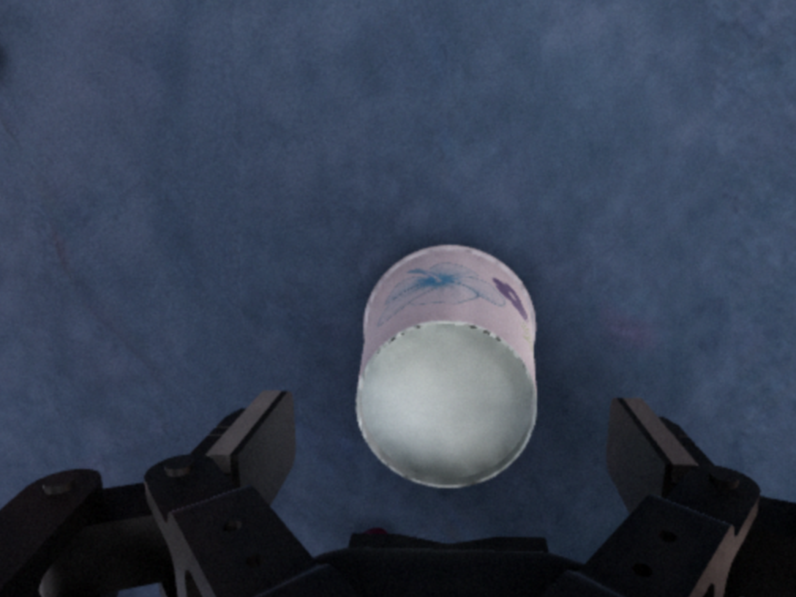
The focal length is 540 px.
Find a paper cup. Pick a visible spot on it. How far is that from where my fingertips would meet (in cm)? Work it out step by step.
Where the fingertips would meet: pixel (450, 417), depth: about 15.1 cm
Paper cup: pixel (477, 318), depth: about 15.4 cm
Ahead = object depth - fingertip depth = 15.4 - 15.1 = 0.3 cm
Right of the fingertips: about 0.8 cm
Down from the fingertips: about -2.8 cm
Straight-line distance = sqrt(ahead^2 + right^2 + down^2) = sqrt(0.3^2 + 0.8^2 + (-2.8)^2) = 2.9 cm
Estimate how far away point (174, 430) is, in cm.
24.7
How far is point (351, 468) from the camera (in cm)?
25.0
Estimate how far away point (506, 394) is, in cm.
15.7
